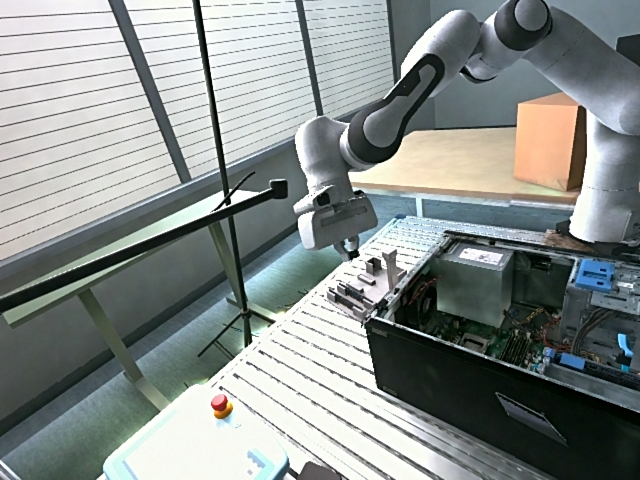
Could you estimate how far the point at (418, 172) is from the camera in centimeters? Reply in plain English. -> It's roughly 195 cm from the lens.
At what distance from the camera does the point at (107, 432) appear in centimeters? Reply in plain English. -> 179 cm or so.
How far away does the point at (470, 374) sit from the point where this was shot in centimeters? Reply in plain English. -> Maybe 51 cm.
Which lies at a shorter distance from the camera: the point at (357, 419) or the point at (89, 435)? Reply in plain English. -> The point at (357, 419) is the nearer one.
how far the point at (418, 172) from the point at (470, 374)
Give it in centimeters. Reply in plain English. -> Roughly 159 cm in a straight line.
Figure out whether the point at (396, 389) or the point at (448, 175) is nearer the camera. Reply in plain English. -> Looks like the point at (396, 389).
